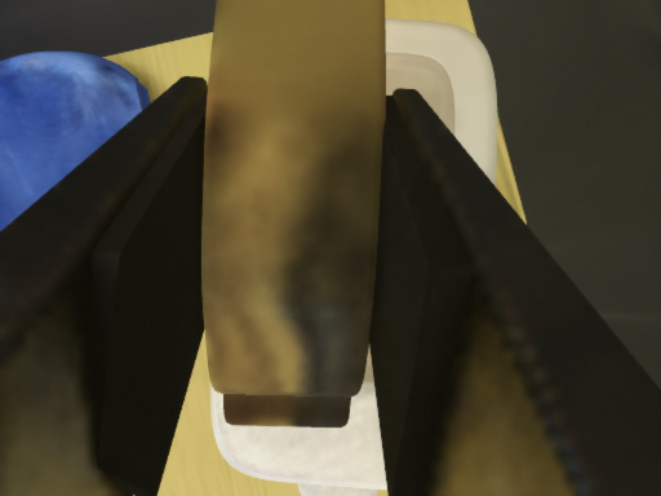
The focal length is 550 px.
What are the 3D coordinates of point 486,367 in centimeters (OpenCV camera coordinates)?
(1.0, 0.8, 3.7)

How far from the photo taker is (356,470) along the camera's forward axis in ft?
0.788

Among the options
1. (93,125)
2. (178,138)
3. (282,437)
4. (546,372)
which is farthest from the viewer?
(93,125)

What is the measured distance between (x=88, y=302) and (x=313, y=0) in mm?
53

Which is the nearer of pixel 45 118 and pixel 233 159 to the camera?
pixel 233 159

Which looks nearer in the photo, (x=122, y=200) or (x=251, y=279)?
(x=122, y=200)

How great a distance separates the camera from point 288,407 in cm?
10.1

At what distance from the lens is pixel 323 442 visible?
0.793 ft

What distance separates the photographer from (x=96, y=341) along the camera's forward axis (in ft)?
0.137

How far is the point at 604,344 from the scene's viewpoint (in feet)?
0.108

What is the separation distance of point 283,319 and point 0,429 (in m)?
0.047

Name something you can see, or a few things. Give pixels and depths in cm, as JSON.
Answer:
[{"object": "brown toast slice", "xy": [311, 268], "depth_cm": 7.2}]

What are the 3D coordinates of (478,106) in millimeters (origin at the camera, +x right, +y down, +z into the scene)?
(68, -65, 255)

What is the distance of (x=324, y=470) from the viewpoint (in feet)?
0.789

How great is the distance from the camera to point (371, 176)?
71 millimetres

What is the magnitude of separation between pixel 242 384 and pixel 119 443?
3.7 cm

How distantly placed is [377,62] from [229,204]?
27mm

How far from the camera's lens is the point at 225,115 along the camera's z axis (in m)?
0.070
